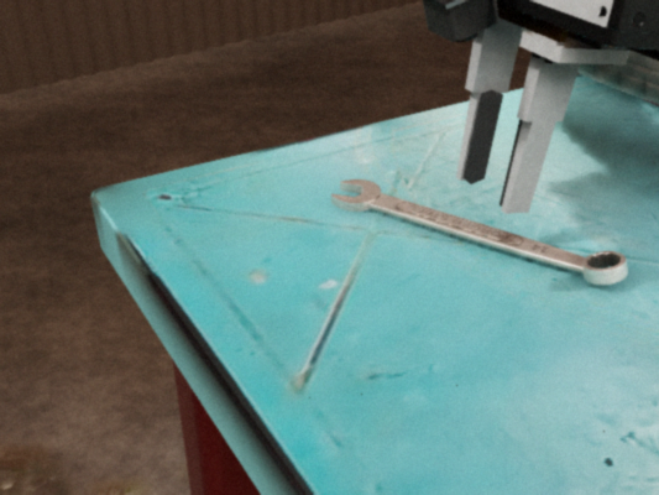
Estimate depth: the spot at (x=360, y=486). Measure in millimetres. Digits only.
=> 310
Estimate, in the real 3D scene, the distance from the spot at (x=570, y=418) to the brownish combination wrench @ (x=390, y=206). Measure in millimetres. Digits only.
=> 178
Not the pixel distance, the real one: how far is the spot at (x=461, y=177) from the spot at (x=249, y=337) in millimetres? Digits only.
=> 134
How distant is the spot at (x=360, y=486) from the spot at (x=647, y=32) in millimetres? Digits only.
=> 199
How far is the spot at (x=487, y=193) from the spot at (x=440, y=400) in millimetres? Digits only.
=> 183
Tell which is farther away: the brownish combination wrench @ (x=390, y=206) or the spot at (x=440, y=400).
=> brownish combination wrench @ (x=390, y=206)
